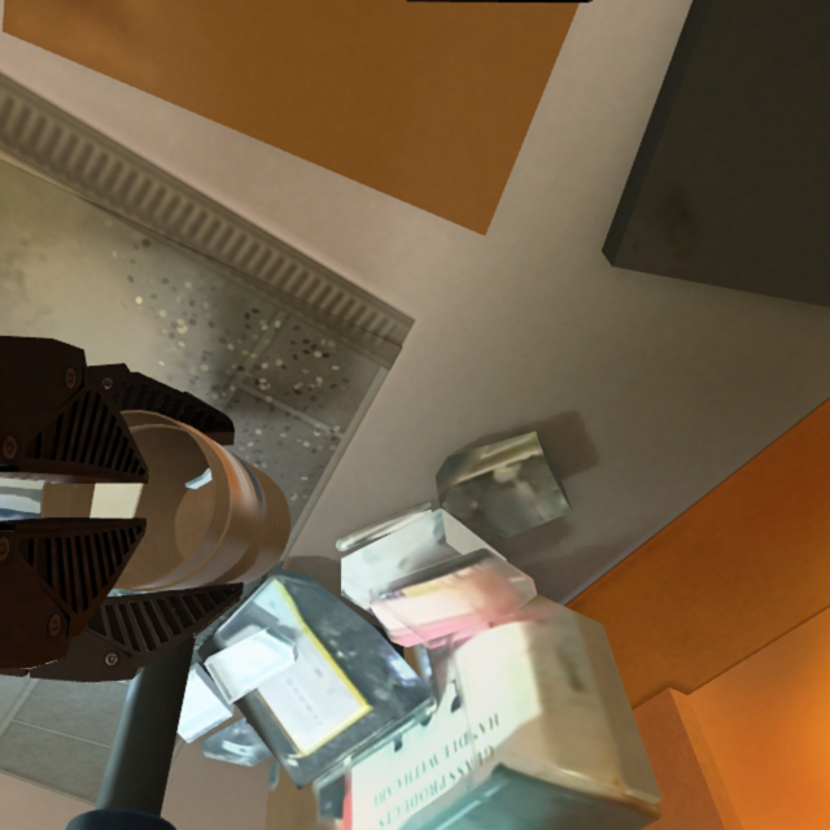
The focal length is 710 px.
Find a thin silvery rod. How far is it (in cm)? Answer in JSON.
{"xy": [379, 529], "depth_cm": 42.2}
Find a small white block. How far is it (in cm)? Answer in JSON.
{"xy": [269, 643], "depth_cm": 45.4}
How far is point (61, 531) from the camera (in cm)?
15.6
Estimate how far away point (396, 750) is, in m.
0.456
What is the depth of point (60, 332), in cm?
33.9
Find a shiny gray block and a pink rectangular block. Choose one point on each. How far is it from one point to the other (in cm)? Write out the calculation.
Shiny gray block: at (474, 479), depth ≈ 37.6 cm
Pink rectangular block: at (413, 617), depth ≈ 42.1 cm
Offset across the image ≈ 9.1 cm
Depth offset = 42.1 − 37.6 = 4.5 cm
Distance = √(offset across the image² + depth offset²) = √(9.1² + 4.5²) = 10.2 cm
